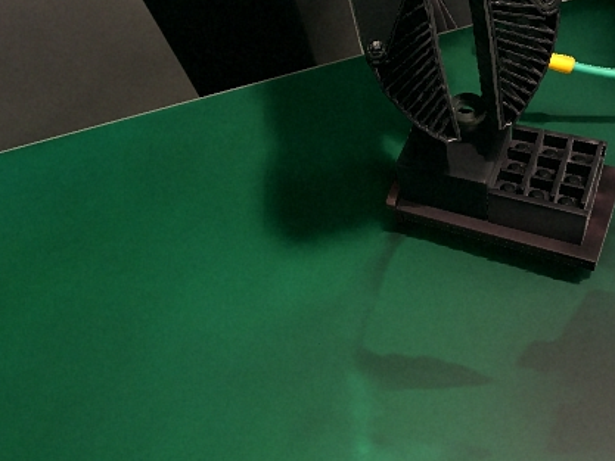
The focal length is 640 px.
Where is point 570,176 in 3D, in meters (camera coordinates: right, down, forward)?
(0.110, -0.023, 0.265)

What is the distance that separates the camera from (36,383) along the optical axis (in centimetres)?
33.0

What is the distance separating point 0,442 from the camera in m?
0.318

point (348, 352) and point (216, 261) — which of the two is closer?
point (348, 352)

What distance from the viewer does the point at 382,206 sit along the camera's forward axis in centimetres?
33.0

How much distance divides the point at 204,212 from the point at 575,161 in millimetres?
193

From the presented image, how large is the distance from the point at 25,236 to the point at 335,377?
0.207 metres

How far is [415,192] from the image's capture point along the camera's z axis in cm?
29.0

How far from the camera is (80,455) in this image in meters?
0.304

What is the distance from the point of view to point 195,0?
58.2 cm

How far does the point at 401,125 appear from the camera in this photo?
1.155 ft

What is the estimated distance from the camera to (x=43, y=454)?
0.309m

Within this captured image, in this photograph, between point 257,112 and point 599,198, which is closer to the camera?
point 599,198

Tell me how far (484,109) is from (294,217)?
12.0cm

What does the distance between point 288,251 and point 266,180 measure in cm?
4.8

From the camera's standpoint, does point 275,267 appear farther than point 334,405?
Yes

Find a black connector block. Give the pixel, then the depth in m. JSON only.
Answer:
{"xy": [556, 205], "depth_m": 0.254}

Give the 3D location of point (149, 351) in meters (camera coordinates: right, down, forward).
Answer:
(-0.078, 0.060, 0.322)
